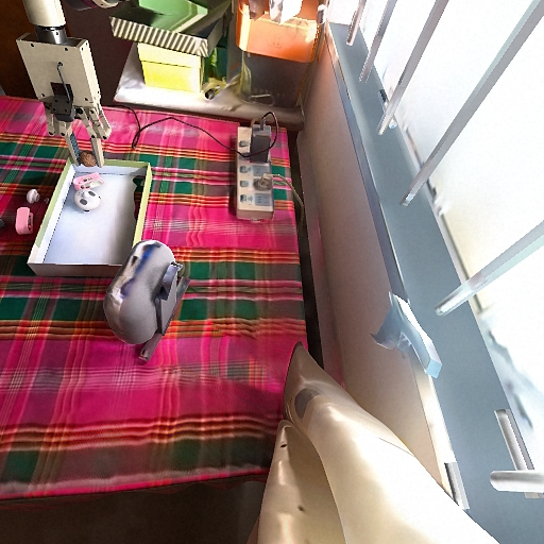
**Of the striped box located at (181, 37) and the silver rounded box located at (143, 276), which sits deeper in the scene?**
The striped box.

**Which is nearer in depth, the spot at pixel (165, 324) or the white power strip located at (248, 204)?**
The spot at pixel (165, 324).

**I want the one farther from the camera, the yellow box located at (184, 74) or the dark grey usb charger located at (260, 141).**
The yellow box.

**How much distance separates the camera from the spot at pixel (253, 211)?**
64.9 centimeters.

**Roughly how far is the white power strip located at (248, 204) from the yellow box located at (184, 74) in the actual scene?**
45.1 centimeters.

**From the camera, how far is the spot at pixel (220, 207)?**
67.3 centimeters.

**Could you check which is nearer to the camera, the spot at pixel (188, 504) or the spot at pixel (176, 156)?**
The spot at pixel (176, 156).

